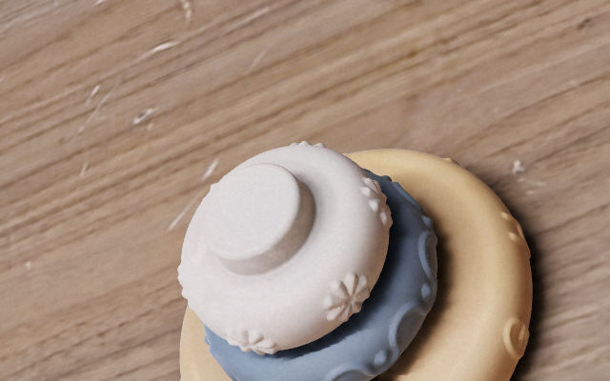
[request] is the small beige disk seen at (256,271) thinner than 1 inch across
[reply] No
